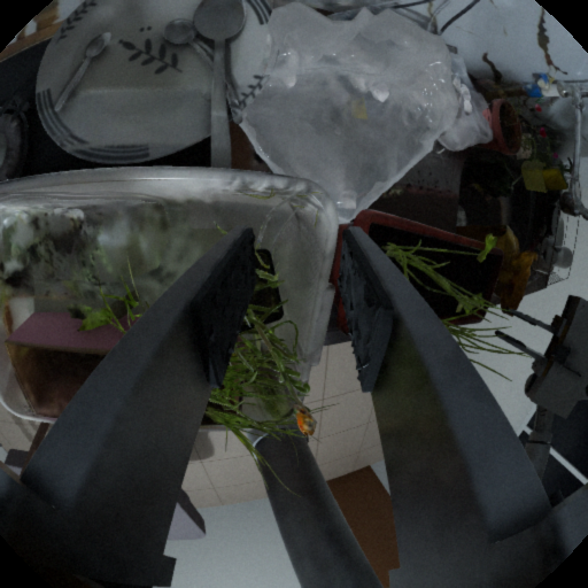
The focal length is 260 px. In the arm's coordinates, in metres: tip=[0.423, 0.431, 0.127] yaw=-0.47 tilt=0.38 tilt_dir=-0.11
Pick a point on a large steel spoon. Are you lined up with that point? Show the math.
Large steel spoon: at (214, 18)
Going straight down, the gripper lands at: (238, 217)
Offset right in the picture ~ -0.032 m
Offset up in the picture ~ 0.229 m
Picture right, in the arm's axes = (cos(yaw), sin(yaw)) = (cos(-0.47), sin(-0.47)) = (0.892, -0.453)
Picture up, in the arm's axes = (-sin(yaw), cos(yaw)) = (0.453, 0.892)
Move = offset right * picture right + offset up * picture up = -0.032 * (0.892, -0.453) + 0.229 * (0.453, 0.892) = (0.075, 0.219) m
Target = tip + move = (0.423, 0.431) + (0.075, 0.219) = (0.498, 0.650) m
Length of the move = sqrt(0.075**2 + 0.219**2) = 0.231 m
Lined up (within 0.02 m)? 0.231 >= 0.02, so no
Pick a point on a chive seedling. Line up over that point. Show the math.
Chive seedling: at (210, 410)
Going straight down, the gripper lands at: (238, 217)
Offset right in the picture ~ -0.053 m
Offset up in the picture ~ -0.181 m
Picture right, in the arm's axes = (cos(yaw), sin(yaw)) = (cos(-0.47), sin(-0.47)) = (0.892, -0.453)
Picture up, in the arm's axes = (-sin(yaw), cos(yaw)) = (0.453, 0.892)
Move = offset right * picture right + offset up * picture up = -0.053 * (0.892, -0.453) + (-0.181) * (0.453, 0.892) = (-0.129, -0.137) m
Target = tip + move = (0.423, 0.431) + (-0.129, -0.137) = (0.294, 0.294) m
Length of the move = sqrt((-0.129)**2 + (-0.137)**2) = 0.188 m
Lined up before the move (within 0.02 m)? 0.188 >= 0.02, so no
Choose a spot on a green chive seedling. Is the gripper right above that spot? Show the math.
Green chive seedling: at (388, 248)
Going straight down, the gripper lands at: (238, 217)
Offset right in the picture ~ 0.156 m
Offset up in the picture ~ -0.032 m
Picture right, in the arm's axes = (cos(yaw), sin(yaw)) = (cos(-0.47), sin(-0.47)) = (0.892, -0.453)
Picture up, in the arm's axes = (-sin(yaw), cos(yaw)) = (0.453, 0.892)
Move = offset right * picture right + offset up * picture up = 0.156 * (0.892, -0.453) + (-0.032) * (0.453, 0.892) = (0.125, -0.099) m
Target = tip + move = (0.423, 0.431) + (0.125, -0.099) = (0.548, 0.332) m
Length of the move = sqrt(0.125**2 + (-0.099)**2) = 0.159 m
Lined up (within 0.02 m)? 0.159 >= 0.02, so no
